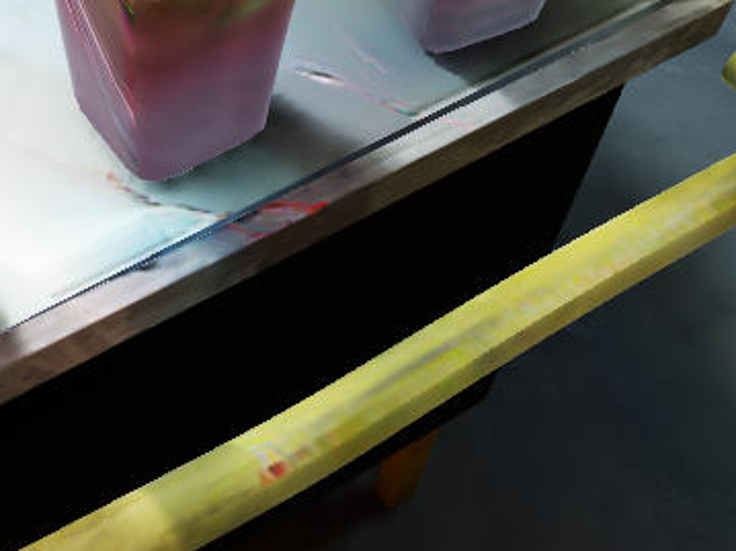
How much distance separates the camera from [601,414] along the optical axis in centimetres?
149.0

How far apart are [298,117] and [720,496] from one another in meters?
1.07

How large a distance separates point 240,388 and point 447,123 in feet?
0.85

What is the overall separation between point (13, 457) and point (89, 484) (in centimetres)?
9.8

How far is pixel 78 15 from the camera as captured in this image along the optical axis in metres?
0.49

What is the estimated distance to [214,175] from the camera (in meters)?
0.56

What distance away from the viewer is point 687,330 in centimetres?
165.2

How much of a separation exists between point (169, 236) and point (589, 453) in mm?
996

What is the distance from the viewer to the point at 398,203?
0.69 meters

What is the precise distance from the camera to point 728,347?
5.437ft

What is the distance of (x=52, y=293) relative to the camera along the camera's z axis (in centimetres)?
52.1

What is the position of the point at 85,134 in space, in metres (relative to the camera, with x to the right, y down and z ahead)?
(-0.138, -0.069, 0.569)

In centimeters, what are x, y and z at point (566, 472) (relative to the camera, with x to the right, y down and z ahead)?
(23.4, 23.2, 141.8)

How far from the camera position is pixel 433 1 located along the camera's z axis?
1.920 ft

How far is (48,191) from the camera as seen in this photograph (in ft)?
1.80

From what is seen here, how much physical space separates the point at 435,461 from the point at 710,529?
1.105 feet

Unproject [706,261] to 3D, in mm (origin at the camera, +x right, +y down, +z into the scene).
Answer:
(485, -21, 1735)
